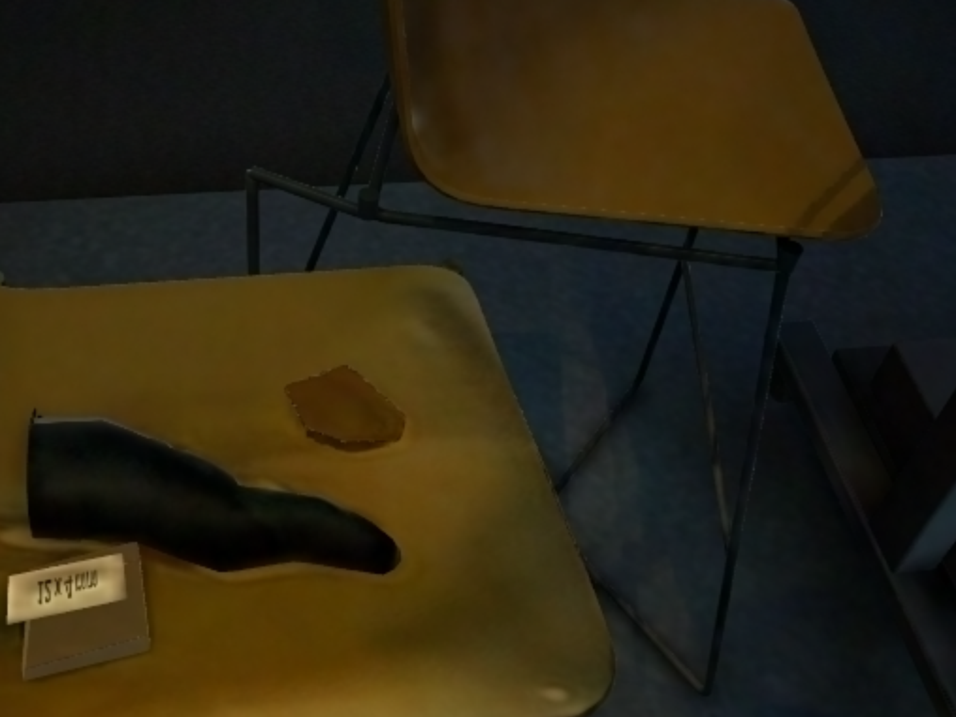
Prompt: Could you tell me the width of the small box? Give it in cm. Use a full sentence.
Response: In reality, the small box is 7.1 cm wide.

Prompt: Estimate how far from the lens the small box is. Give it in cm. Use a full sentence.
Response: The range from the camera to the small box is 74.4 cm.

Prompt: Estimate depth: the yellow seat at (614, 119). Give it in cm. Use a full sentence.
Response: The yellow seat at (614, 119) has a depth from the camera of 113.1 cm.

